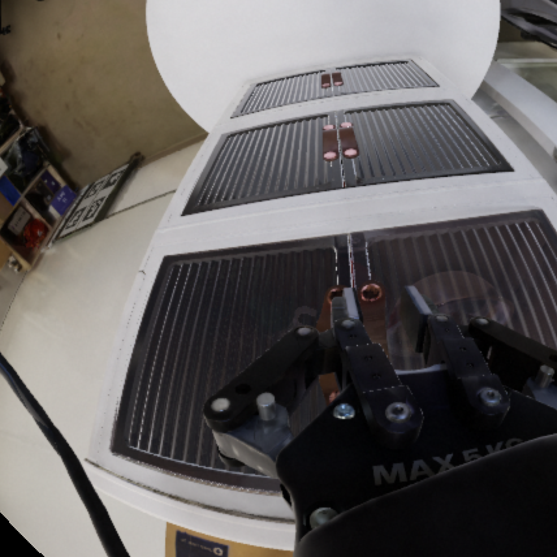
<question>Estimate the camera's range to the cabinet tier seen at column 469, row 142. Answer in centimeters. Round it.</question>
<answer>It's about 28 centimeters away.</answer>
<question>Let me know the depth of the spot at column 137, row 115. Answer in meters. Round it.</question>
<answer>1.43 meters or so.</answer>
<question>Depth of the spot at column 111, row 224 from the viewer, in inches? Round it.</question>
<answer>That's 51 inches.</answer>
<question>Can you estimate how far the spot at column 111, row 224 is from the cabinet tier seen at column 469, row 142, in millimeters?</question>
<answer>Straight line: 1490 millimeters.</answer>
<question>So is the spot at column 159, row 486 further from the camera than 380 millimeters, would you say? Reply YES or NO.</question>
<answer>NO.</answer>
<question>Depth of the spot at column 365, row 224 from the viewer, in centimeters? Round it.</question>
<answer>The depth is 25 centimeters.</answer>
